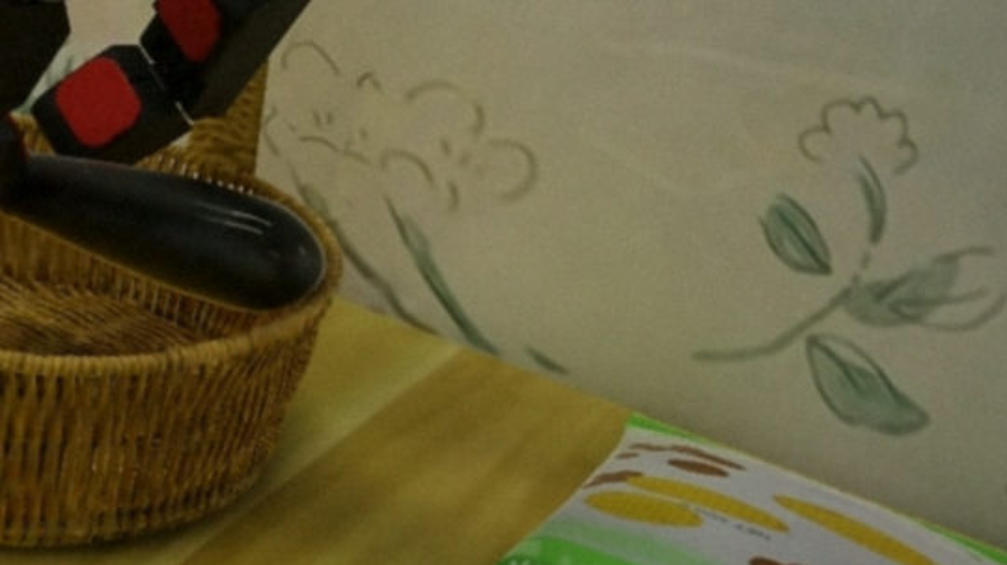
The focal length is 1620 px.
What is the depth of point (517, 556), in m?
0.580
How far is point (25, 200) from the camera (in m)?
0.638
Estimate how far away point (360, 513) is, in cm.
63.8
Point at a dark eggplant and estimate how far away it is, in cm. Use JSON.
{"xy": [107, 200], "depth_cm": 61.7}
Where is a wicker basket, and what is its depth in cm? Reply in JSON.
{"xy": [174, 440], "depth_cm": 58.1}
